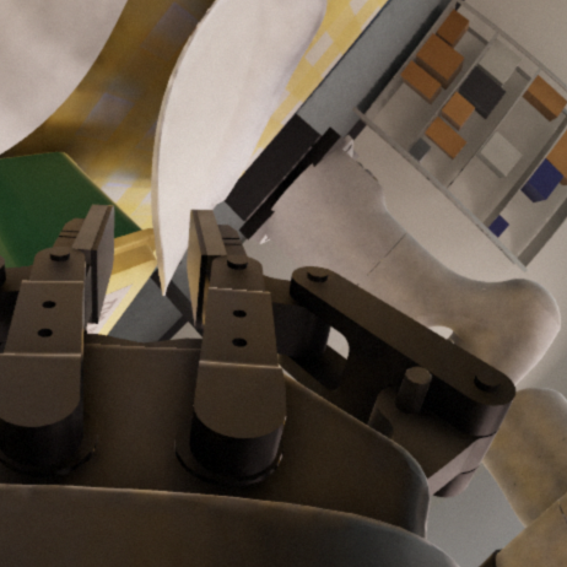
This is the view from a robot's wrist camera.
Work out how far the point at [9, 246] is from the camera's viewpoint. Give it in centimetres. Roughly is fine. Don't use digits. seventeen centimetres
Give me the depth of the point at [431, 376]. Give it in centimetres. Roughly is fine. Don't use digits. nine centimetres
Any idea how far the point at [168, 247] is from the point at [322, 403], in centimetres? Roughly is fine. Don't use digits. twenty-one centimetres
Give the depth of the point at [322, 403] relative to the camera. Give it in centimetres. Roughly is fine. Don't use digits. eight centimetres
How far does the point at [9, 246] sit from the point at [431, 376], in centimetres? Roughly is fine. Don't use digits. sixteen centimetres
